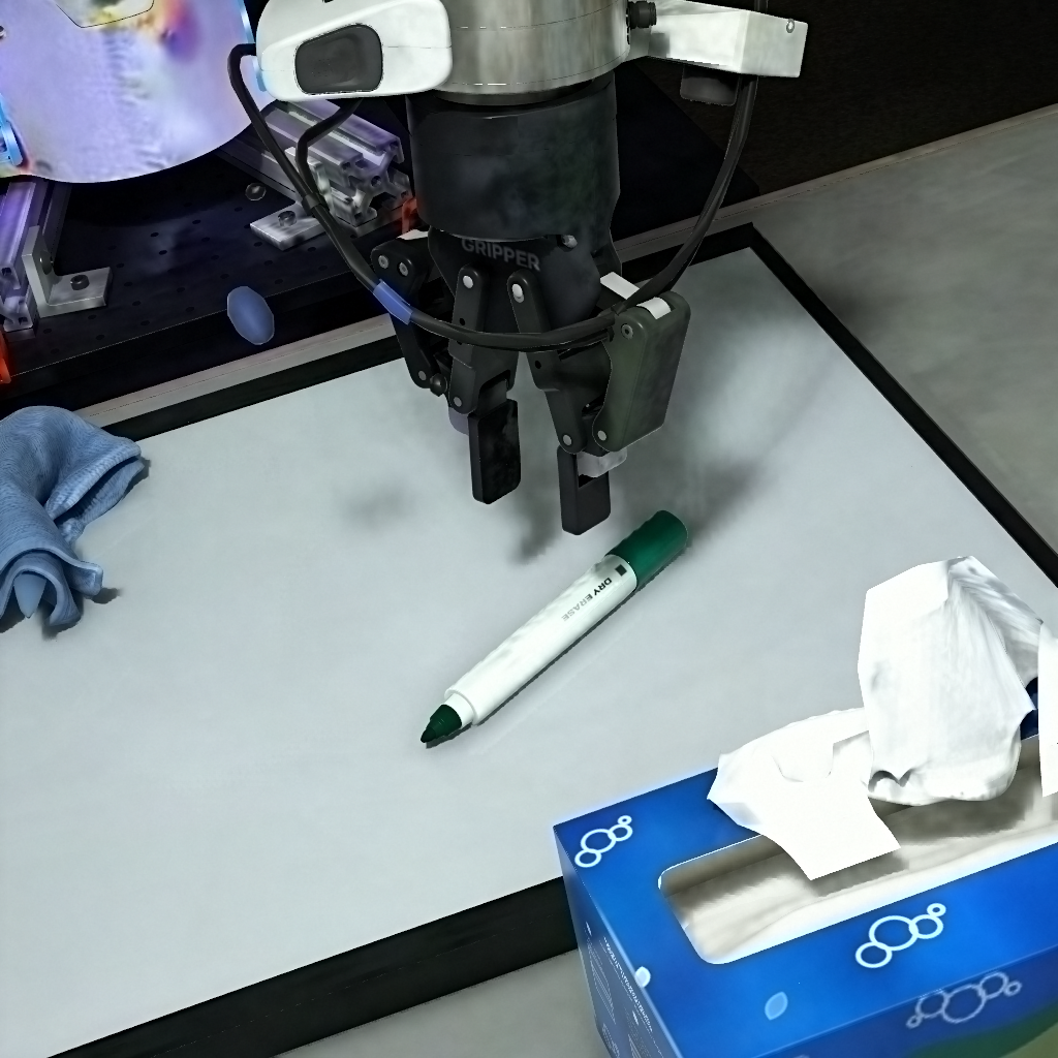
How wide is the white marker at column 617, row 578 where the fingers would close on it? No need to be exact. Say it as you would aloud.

two centimetres

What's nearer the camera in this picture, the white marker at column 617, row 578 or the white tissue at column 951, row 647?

the white tissue

